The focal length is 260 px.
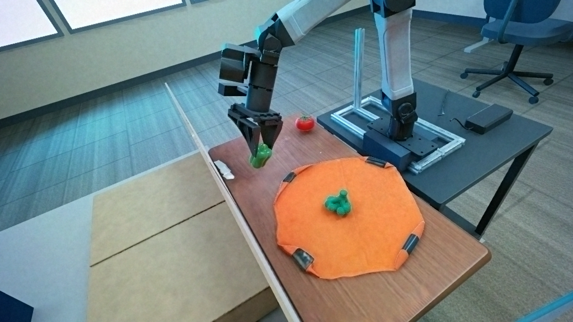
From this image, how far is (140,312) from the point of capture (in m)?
0.479

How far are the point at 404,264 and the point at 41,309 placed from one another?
822 millimetres

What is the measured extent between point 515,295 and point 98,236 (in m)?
1.494

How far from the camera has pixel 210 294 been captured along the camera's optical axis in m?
0.485

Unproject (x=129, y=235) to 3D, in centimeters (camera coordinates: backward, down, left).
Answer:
(-61.8, 17.6, 37.0)

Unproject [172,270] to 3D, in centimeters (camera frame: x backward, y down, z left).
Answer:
(-53.4, 22.3, 23.2)

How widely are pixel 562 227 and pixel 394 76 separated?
4.413 feet

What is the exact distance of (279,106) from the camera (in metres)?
2.528

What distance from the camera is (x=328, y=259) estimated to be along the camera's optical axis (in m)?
0.493

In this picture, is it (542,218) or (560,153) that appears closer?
(542,218)

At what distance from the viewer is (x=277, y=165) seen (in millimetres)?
719

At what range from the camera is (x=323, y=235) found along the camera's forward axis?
0.532 metres

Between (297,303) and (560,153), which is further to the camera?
(560,153)

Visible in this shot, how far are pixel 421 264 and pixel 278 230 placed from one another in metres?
0.273

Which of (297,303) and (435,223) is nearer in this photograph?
(297,303)

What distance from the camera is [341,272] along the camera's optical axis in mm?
470

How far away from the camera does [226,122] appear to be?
244.6 cm
